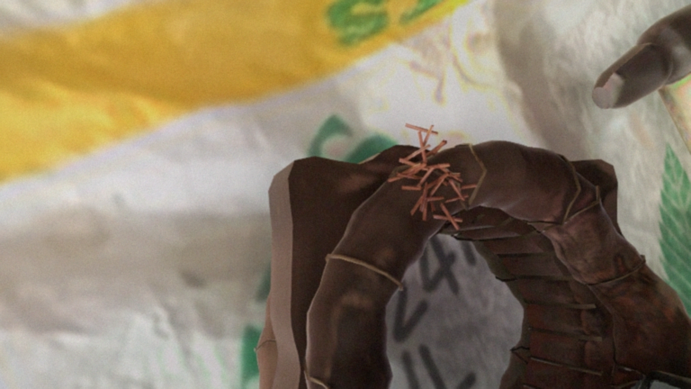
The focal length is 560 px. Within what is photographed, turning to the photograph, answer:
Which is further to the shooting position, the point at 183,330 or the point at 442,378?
the point at 442,378

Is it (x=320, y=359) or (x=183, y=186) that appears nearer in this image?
(x=320, y=359)

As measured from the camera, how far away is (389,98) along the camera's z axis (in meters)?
0.207

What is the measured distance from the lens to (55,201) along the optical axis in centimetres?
15.3

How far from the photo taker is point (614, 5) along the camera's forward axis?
263 millimetres

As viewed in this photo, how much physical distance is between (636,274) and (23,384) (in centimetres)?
17.3

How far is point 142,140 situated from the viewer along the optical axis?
0.531 feet

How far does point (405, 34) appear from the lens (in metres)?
0.204

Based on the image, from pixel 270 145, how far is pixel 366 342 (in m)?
0.084

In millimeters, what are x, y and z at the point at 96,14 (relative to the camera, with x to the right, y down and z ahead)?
(-66, -48, 147)

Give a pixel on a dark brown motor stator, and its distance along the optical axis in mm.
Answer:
(576, 243), 153 mm

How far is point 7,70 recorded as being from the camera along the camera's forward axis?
14.1 centimetres

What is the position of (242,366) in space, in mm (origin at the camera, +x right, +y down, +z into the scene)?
(-33, 56, 179)

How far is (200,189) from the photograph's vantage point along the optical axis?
0.172 meters

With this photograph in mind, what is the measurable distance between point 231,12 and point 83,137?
0.184 ft

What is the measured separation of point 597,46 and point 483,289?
12.9 cm

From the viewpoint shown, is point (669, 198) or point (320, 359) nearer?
point (320, 359)

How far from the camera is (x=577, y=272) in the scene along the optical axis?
0.162 meters
